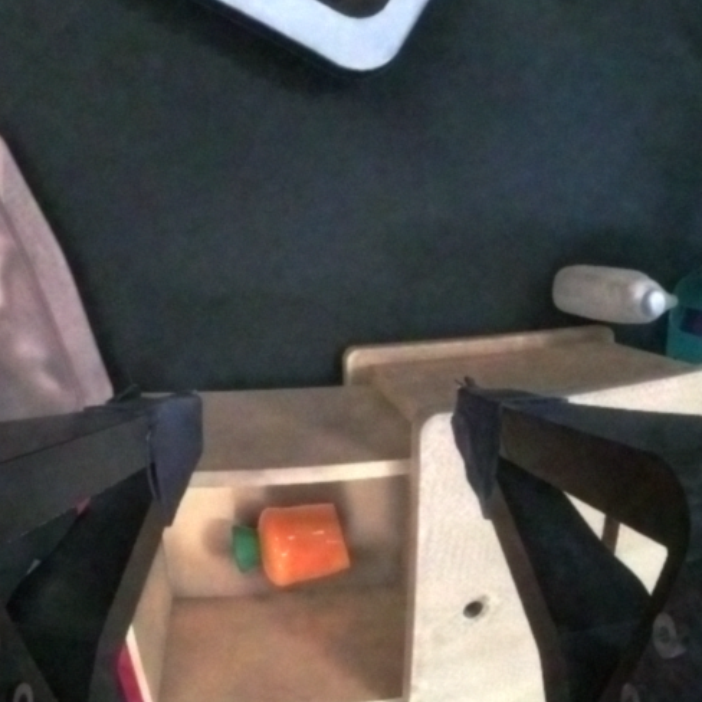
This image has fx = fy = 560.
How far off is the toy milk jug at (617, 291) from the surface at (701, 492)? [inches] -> roughly 8.1 in
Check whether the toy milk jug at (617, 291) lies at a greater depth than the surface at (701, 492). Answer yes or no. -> yes
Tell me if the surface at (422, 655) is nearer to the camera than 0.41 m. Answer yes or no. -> yes
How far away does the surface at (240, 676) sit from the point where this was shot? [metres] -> I'd estimate 0.205 m.
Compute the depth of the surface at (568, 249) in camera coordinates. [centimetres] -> 27.8 cm.
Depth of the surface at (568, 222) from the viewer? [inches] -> That's 10.8 in.
